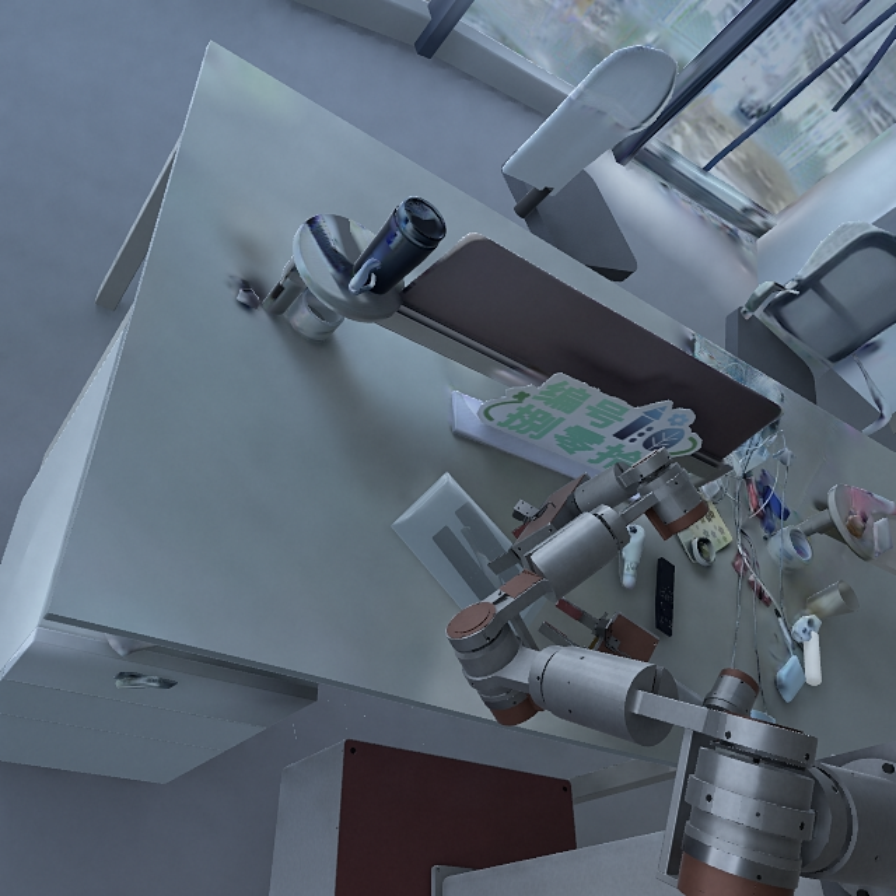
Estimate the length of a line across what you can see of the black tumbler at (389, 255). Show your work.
Actual size ≈ 7.3 cm
Edges: (373, 239), (408, 274)
Apparent size = √((408 − 373)² + (274 − 239)²) = 49 px
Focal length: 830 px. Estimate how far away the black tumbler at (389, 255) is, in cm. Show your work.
Distance from the camera = focal length × actual size / apparent size = 830 × 7.3 / 49 = 123.7 cm
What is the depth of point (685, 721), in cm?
78.2
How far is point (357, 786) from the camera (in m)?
1.531
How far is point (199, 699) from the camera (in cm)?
119.1
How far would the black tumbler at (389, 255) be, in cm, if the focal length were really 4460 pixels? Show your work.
Distance from the camera = focal length × actual size / apparent size = 4460 × 7.3 / 49 = 664.4 cm
